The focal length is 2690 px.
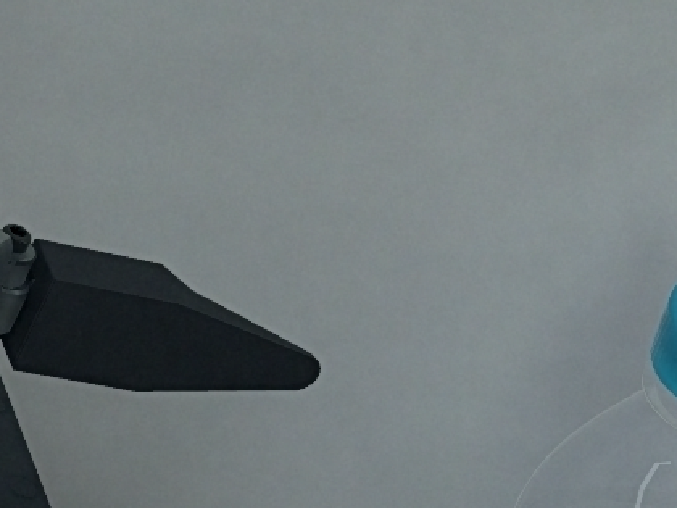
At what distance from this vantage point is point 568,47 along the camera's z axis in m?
0.67

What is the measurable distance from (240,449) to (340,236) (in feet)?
0.24

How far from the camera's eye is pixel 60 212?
26.58 inches

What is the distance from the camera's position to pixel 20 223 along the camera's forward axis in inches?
26.60

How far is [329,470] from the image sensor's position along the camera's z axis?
0.74 metres

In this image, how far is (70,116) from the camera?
658mm

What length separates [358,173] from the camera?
0.68m

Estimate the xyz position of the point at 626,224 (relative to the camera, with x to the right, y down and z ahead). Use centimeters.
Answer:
(7.4, -0.8, 70.1)

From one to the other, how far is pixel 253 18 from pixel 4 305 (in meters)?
0.20

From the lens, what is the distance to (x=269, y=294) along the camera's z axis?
70.0 cm

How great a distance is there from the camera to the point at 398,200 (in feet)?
2.25

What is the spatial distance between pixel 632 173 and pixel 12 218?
159 millimetres

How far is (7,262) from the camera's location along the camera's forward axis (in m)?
0.46

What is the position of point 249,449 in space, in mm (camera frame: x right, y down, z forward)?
(-24, 53, 731)

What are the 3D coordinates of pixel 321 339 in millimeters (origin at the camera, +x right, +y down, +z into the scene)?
(-4, 23, 711)
